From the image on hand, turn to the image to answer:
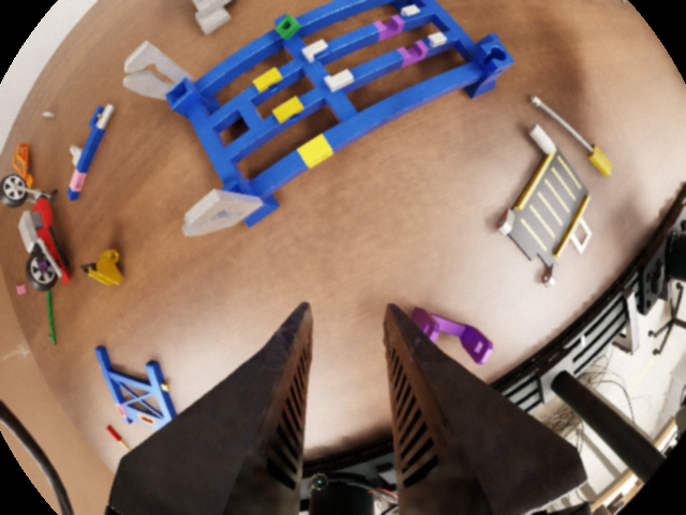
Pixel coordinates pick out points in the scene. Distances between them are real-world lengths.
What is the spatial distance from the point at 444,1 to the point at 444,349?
318mm

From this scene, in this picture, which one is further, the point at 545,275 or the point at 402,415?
the point at 545,275

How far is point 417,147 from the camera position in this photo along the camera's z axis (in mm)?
176

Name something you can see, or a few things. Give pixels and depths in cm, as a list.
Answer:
- pin [599,156]: 15.7 cm
- ramp [566,203]: 17.3 cm
- post [78,179]: 18.2 cm
- motorbike [43,238]: 16.6 cm
- yellow bracket [110,275]: 18.2 cm

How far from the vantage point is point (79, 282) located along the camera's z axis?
0.204m

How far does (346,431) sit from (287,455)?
0.204 metres

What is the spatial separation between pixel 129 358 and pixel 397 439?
303 millimetres

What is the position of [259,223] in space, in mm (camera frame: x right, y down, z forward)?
(-61, -25, 188)

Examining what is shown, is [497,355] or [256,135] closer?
[256,135]

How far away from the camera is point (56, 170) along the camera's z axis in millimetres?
184

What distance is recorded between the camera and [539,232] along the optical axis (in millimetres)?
178

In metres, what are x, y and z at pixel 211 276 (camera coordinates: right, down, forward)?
(-0.106, 0.015, 0.196)

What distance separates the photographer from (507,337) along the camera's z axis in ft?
0.647

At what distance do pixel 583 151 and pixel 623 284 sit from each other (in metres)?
0.149

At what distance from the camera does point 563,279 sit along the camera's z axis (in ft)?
0.615

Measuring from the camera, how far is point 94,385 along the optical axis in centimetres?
23.0

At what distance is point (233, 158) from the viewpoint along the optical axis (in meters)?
0.157

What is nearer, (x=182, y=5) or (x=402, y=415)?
(x=402, y=415)
